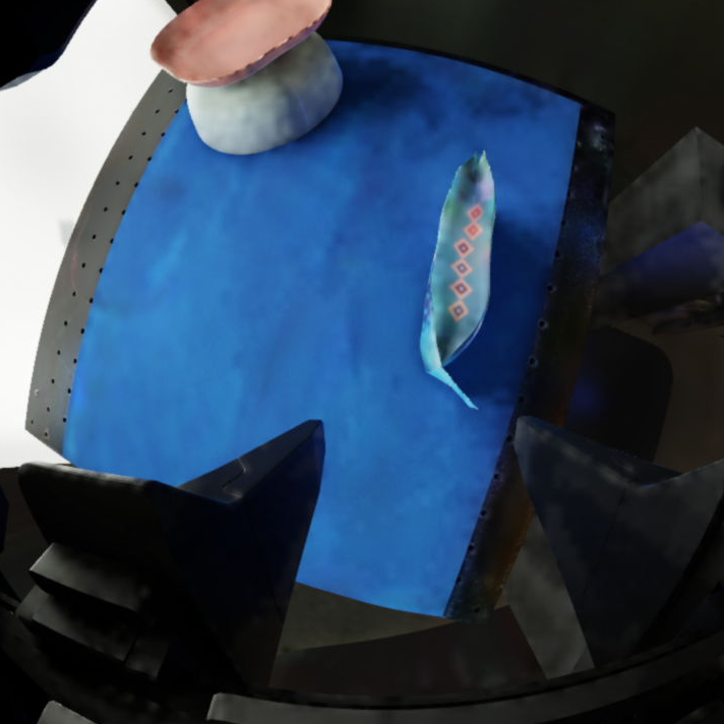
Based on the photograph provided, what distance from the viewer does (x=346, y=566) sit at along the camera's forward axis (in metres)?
0.27

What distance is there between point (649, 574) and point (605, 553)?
0.52 inches

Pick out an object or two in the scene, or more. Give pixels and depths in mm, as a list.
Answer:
- pink dish (212,57): 223 mm
- blue packet (455,270): 202 mm

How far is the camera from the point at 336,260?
0.28m

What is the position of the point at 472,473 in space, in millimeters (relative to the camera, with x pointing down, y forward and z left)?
(81, 262, -79)

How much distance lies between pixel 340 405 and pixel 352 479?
5.5cm

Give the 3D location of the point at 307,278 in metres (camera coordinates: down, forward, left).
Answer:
(-0.062, 0.282, 0.041)

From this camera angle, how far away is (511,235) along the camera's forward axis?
27.0 cm

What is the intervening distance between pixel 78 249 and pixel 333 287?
28.1 cm

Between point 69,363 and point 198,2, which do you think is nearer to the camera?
point 198,2

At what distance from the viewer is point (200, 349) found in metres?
0.29

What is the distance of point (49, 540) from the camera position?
4.3 centimetres

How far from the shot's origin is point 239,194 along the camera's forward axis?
29.3cm

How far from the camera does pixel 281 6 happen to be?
0.22 metres

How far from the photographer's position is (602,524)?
6.0 cm

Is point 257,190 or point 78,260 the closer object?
point 257,190

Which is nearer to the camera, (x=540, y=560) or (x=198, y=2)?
(x=198, y=2)

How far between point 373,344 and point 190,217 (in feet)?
0.64
